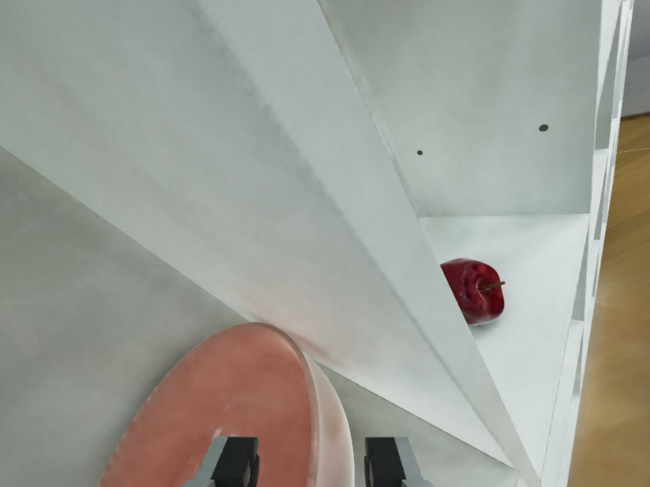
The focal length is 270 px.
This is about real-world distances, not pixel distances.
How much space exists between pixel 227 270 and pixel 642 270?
1207 millimetres

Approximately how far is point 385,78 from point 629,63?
4.643 feet

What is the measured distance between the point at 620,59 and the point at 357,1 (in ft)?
2.29

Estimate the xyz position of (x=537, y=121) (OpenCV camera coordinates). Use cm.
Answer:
(19.8, -11.2, 26.2)

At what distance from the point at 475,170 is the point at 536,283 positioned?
144 millimetres

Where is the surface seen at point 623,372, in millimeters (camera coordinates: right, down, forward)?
(762, 333, 673)

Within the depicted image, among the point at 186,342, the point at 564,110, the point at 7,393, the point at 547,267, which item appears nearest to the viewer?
the point at 7,393

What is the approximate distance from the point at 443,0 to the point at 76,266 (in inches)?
12.91

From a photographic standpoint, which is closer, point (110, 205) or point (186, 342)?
point (110, 205)

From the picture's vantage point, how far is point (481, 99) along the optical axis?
0.894 feet

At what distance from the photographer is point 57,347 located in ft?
0.51

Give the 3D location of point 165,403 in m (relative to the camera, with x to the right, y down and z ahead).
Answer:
(-0.105, 0.106, 0.173)

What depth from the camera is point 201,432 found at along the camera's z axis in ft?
0.60

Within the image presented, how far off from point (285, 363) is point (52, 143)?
160 millimetres

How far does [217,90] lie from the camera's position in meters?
0.02

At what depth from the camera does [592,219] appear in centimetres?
41.4

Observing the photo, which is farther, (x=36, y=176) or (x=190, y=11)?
(x=36, y=176)

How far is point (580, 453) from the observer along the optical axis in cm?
61.7

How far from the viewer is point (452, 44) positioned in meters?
0.25

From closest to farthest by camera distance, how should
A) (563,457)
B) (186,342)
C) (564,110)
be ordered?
1. (186,342)
2. (564,110)
3. (563,457)

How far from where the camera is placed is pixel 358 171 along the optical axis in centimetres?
3.0

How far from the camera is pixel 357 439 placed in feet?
0.52

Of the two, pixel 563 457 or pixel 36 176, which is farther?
pixel 563 457
